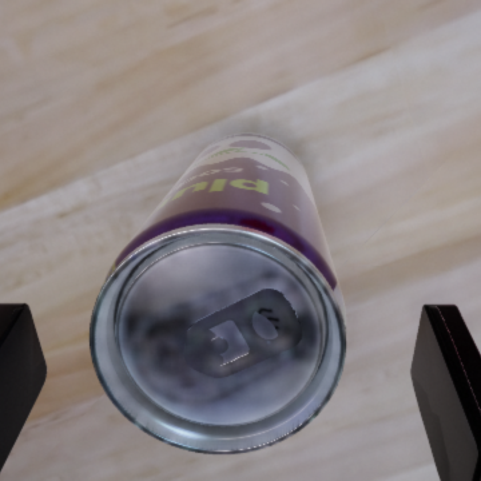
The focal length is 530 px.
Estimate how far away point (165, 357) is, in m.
0.108
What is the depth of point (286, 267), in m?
0.103
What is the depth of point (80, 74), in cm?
21.7
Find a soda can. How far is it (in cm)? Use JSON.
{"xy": [215, 263], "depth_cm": 10.2}
